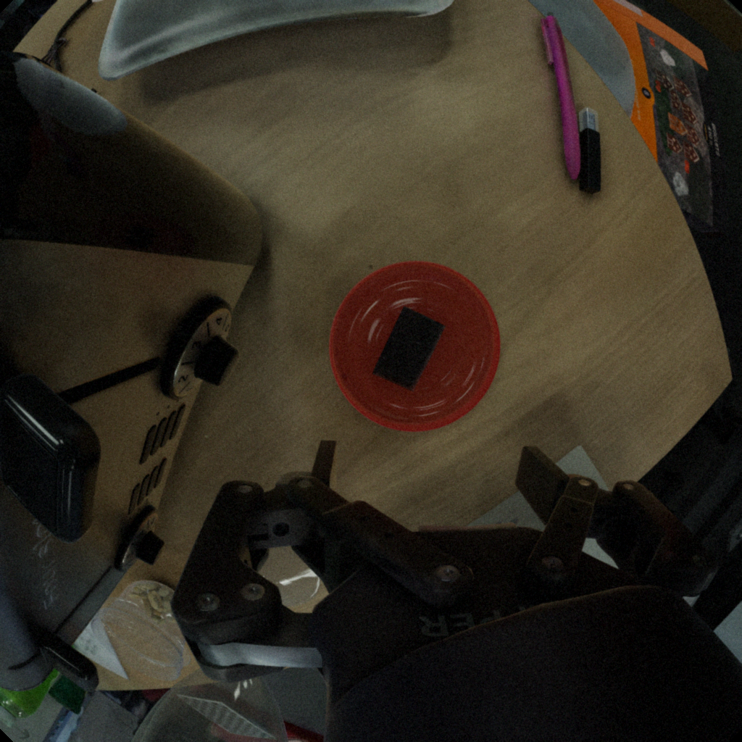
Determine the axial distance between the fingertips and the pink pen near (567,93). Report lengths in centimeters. Roughly 2.5 cm.
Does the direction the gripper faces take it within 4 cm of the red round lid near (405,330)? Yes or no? No
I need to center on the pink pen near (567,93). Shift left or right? My answer: right.
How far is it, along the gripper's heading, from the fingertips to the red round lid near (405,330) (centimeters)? That'd be 2.6 cm.
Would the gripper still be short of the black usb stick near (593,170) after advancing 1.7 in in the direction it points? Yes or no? No
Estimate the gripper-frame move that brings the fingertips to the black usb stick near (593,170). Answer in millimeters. The gripper should go 106 mm right, 158 mm up and 24 mm forward.
